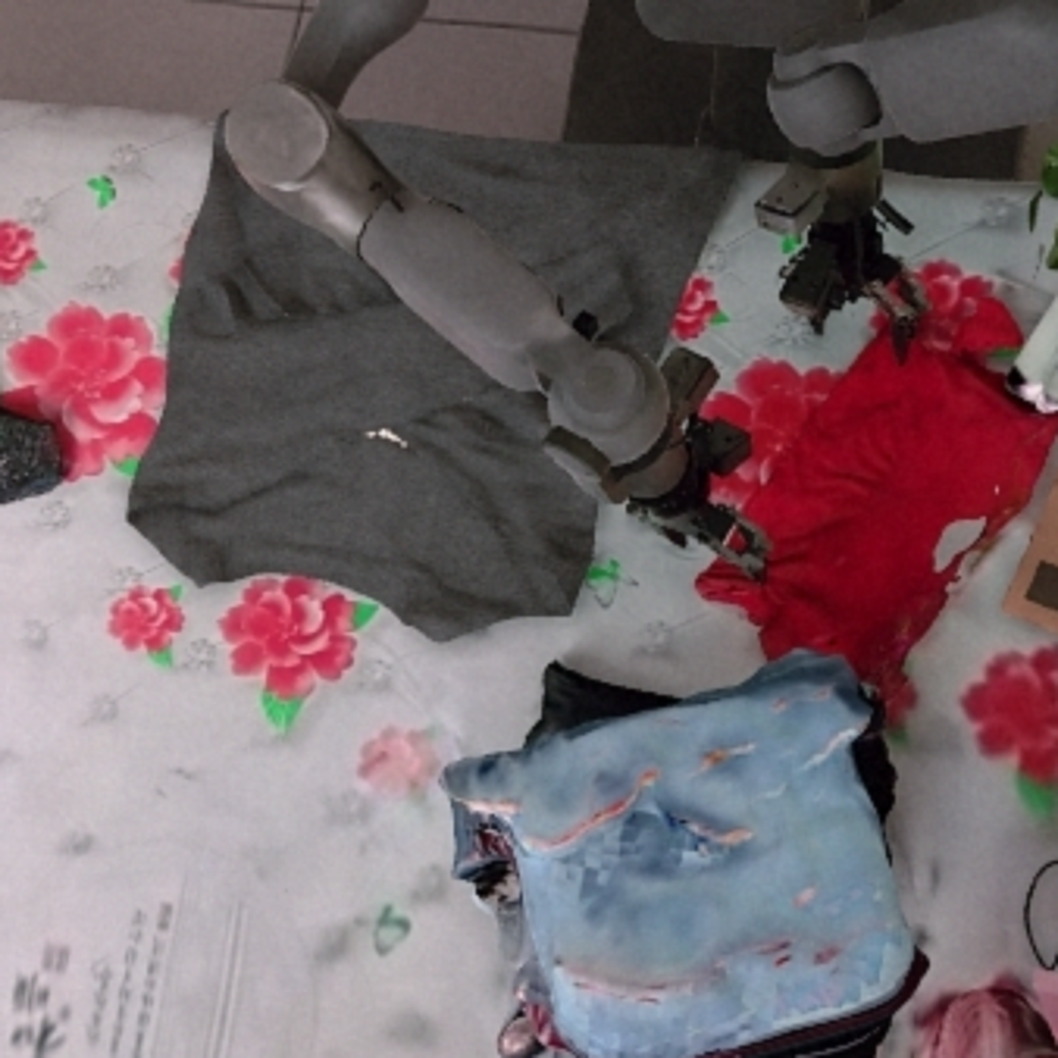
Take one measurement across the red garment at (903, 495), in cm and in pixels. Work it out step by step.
Real size ≈ 19.9 cm
Endpoints: (804, 425), (979, 549)
Size in the image = √((979 - 804)² + (549 - 425)²) = 214 px
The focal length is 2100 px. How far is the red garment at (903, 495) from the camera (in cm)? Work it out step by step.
Distance from the camera = focal length · real size / size in the image = 2100 · 19.9 / 214 = 195.3 cm
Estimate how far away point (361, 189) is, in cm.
171.3
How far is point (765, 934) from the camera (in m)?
1.55
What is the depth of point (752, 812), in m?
1.58
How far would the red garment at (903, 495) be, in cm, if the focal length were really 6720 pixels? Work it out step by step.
Distance from the camera = focal length · real size / size in the image = 6720 · 19.9 / 214 = 624.9 cm
